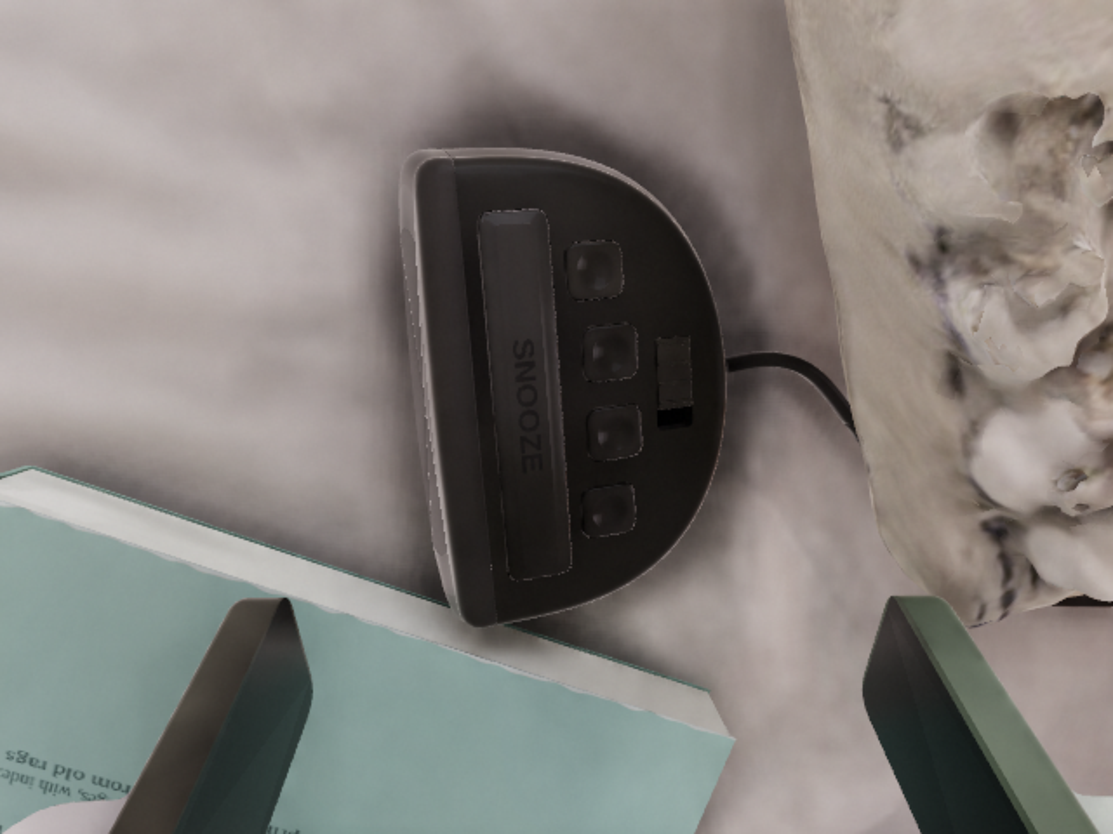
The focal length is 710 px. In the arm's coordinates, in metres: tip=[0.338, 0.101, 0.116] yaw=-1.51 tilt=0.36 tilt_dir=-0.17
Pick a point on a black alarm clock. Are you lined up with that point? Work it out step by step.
Black alarm clock: pixel (621, 311)
Spot straight below the gripper: (566, 528)
Gap right in the picture ≈ 0.011 m
Gap up in the picture ≈ 0.041 m
Picture right, in the arm's axes = (cos(yaw), sin(yaw)) = (cos(-1.51), sin(-1.51)) = (0.061, -0.998)
Picture up, in the arm's axes = (-sin(yaw), cos(yaw)) = (0.998, 0.061)
Move = gap right × picture right + gap up × picture up = 0.011 × (0.061, -0.998) + 0.041 × (0.998, 0.061) = (0.042, -0.008) m
New position = tip + move = (0.338, 0.101) + (0.042, -0.008) = (0.380, 0.093) m
Distance to move = √(0.042² + (-0.008)²) = 0.043 m
Lined up (within 0.02 m)? 0.043 ≥ 0.02, so no
